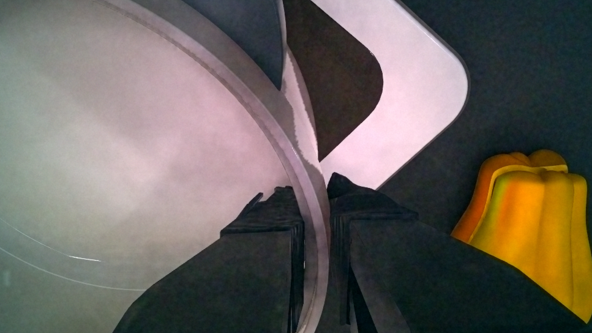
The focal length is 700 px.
how far away is the spot at pixel (160, 24) from the camera in this shot
a. 1 in b. 4 in c. 9 in d. 2 in
-> b
What depth would a depth sensor at the camera report for the spot at pixel (302, 199)?
a. 8 in b. 5 in c. 14 in
-> b
What's the camera's distance to the spot at pixel (473, 306)?
a. 2 in b. 3 in
-> b
camera distance: the spot at pixel (299, 209) less than the spot at pixel (436, 239)?
a. No b. Yes
-> a
How much is the distance from the spot at pixel (473, 306) to the spot at pixel (436, 239)? (Unit: inches) Roughly is fine.
-> 1 in
